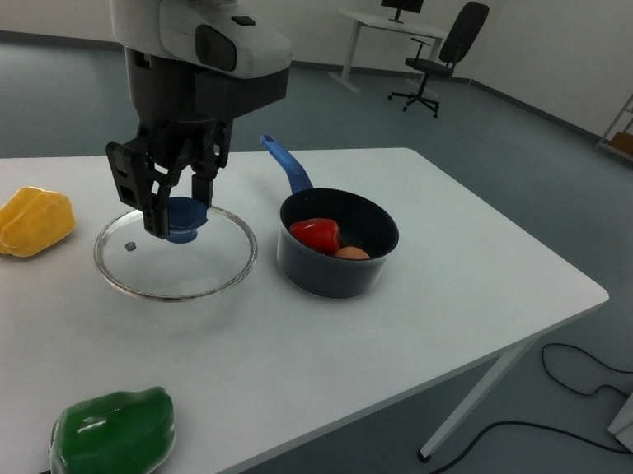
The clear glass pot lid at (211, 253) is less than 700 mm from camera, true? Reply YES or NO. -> YES.
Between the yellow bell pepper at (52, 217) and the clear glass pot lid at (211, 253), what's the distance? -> That's roughly 232 mm.
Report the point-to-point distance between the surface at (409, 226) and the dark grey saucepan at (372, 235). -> About 143 mm apart.
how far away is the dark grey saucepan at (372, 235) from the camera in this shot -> About 592 mm from the camera.
